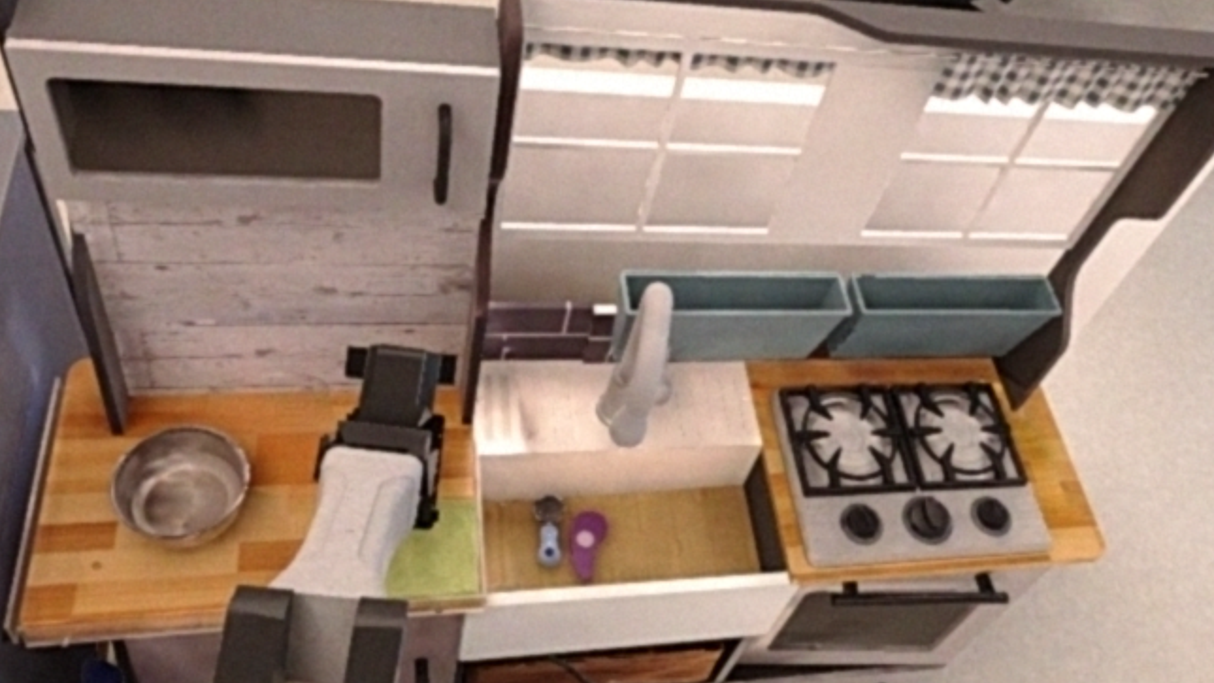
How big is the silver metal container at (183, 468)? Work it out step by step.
Real size: about 11.6 cm
Edge pixels: (134, 531), (227, 438)
Size in pixels = sqrt((227 - 134)^2 + (531 - 438)^2) = 132 px
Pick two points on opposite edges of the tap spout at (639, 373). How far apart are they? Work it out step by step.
Real size: about 15.9 cm
Edge pixels: (621, 446), (662, 283)
Size in pixels = sqrt((662 - 621)^2 + (446 - 283)^2) = 168 px
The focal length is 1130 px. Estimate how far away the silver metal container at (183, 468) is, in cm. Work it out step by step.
Depth = focal length * real size / size in pixels = 1130 * 11.6 / 132 = 99.3 cm
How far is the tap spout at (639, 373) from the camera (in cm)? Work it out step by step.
Depth = focal length * real size / size in pixels = 1130 * 15.9 / 168 = 106.9 cm
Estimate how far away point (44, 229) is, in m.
1.183
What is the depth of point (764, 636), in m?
1.402
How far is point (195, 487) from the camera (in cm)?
109.4
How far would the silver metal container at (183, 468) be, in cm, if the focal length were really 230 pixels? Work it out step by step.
Depth = focal length * real size / size in pixels = 230 * 11.6 / 132 = 20.2 cm
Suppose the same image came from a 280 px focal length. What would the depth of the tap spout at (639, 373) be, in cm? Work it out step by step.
Depth = focal length * real size / size in pixels = 280 * 15.9 / 168 = 26.5 cm
